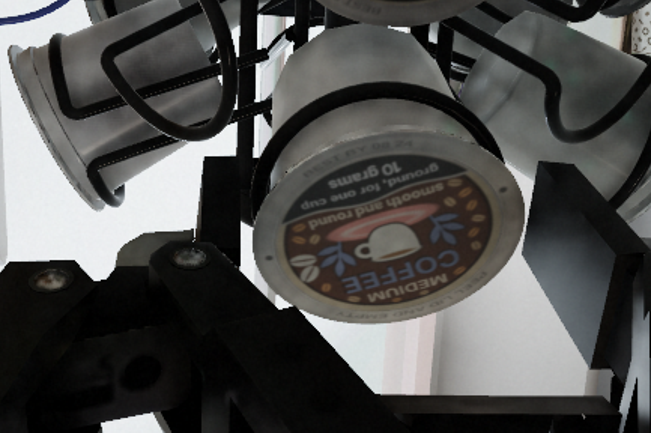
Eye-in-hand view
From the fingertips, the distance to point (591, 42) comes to 8.7 centimetres.
